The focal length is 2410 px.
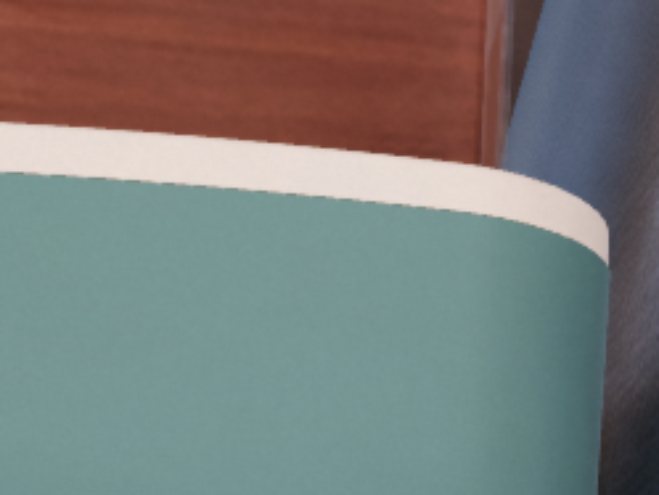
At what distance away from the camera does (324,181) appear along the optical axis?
0.463m

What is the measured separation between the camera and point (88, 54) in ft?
2.059

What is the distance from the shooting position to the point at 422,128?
2.066ft

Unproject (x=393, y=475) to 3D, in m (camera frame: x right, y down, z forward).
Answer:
(0.012, 0.042, 0.448)

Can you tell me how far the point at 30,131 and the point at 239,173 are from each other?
4.1cm

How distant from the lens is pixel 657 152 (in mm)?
671

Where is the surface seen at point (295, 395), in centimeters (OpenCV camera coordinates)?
(-0.6, 2.8, 45.1)

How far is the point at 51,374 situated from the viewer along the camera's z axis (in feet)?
1.470

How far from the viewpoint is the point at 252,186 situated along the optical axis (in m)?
0.462

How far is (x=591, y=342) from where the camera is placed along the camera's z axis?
0.475 m

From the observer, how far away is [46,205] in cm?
45.7

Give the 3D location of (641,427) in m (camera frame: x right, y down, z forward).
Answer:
(0.071, 0.041, 0.552)

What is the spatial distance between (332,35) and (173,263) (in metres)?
0.191

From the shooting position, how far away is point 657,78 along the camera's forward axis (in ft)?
2.375
